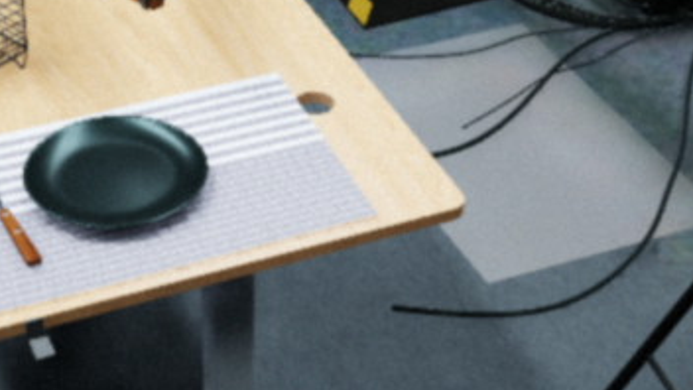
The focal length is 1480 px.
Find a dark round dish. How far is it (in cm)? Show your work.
Position in the image: (73, 172)
Opposite edges: (23, 171), (208, 171)
Size in the image = 208 - 23 = 185 px
True size ≈ 21.1 cm
Distance from the camera = focal length × true size / size in the image = 1480 × 21.1 / 185 = 168.8 cm
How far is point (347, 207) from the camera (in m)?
1.68
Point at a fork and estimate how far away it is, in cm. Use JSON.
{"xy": [28, 251], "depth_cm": 160.6}
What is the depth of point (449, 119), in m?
2.91
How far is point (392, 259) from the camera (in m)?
2.60
